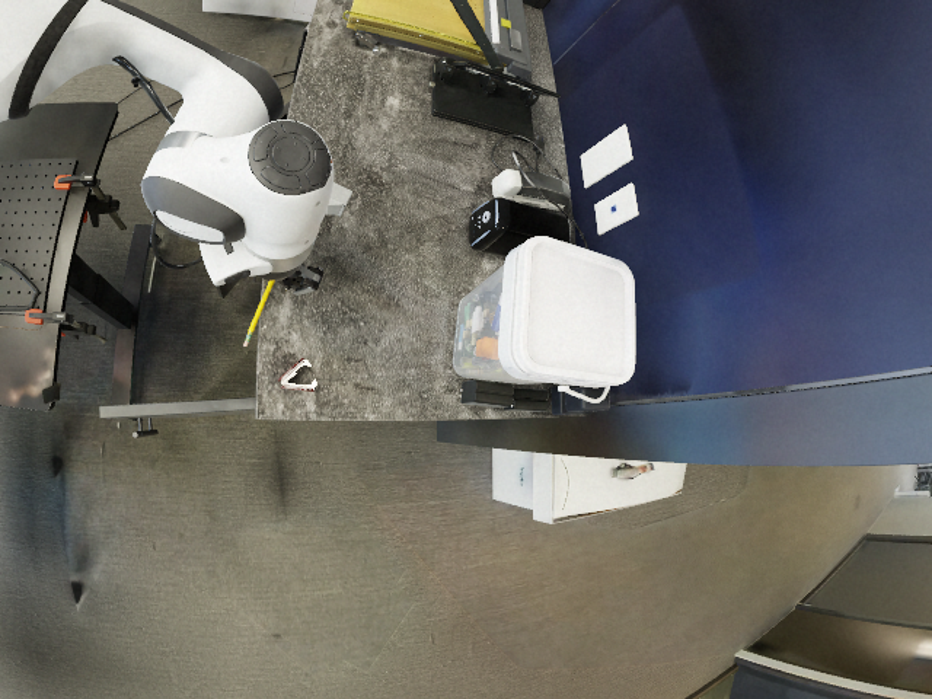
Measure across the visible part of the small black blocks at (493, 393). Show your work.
Physical size ≈ 9.1 cm
Edges: (460, 390), (513, 396)
Size in the image = √((513 − 460)² + (396 − 390)²) = 53 px
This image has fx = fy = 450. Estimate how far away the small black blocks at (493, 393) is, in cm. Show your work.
Distance = focal length × physical size ÷ size in the image = 450 × 9.1 ÷ 53 = 77.3 cm
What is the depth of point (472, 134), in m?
0.862
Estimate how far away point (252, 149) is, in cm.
29.4
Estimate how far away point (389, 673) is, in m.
1.398
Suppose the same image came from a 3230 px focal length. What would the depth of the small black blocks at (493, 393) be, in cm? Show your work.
Distance = focal length × physical size ÷ size in the image = 3230 × 9.1 ÷ 53 = 554.6 cm
